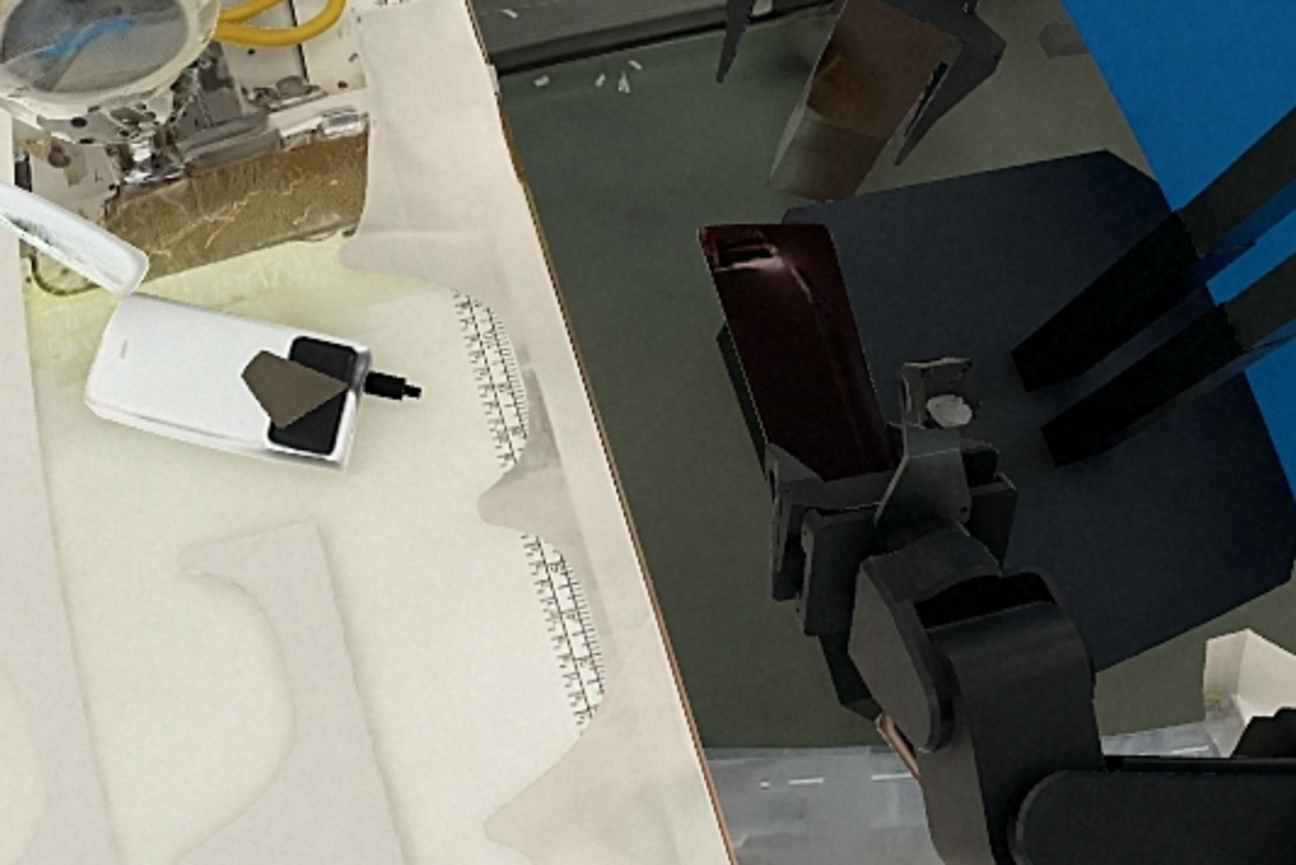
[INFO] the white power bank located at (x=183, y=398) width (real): 7.0 cm
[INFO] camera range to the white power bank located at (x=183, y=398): 55.9 cm
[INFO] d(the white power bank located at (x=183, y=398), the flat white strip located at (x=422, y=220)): 17.2 cm
